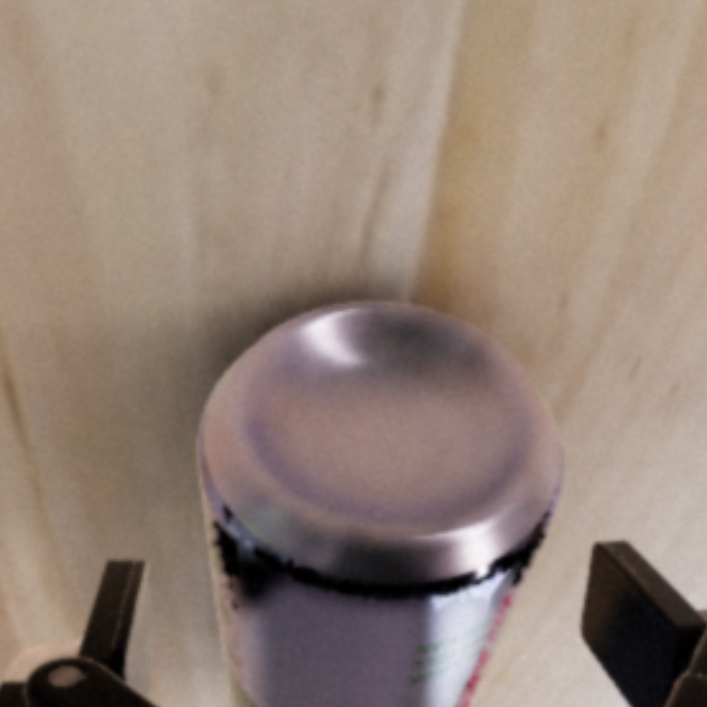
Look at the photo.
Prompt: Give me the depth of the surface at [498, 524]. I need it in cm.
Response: Looks like 10.3 centimeters.

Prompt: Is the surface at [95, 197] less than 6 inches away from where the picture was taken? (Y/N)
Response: Y

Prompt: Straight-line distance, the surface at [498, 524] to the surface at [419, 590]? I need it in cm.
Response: approx 1.3 centimeters

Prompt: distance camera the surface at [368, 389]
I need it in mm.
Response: 127 millimeters.

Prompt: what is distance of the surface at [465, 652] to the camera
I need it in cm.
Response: Approximately 11.8 centimeters.

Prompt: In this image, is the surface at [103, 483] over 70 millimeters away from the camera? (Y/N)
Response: Y

